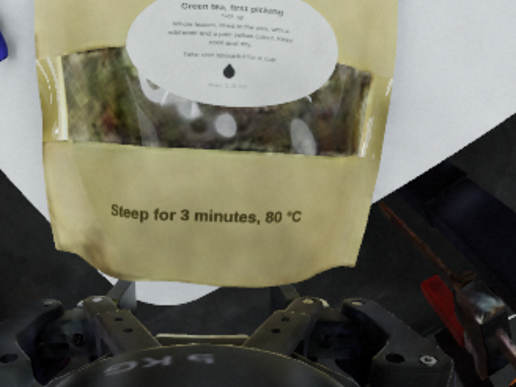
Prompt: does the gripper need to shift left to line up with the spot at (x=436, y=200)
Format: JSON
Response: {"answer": false}

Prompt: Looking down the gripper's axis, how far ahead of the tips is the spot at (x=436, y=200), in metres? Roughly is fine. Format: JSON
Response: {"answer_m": 0.22}

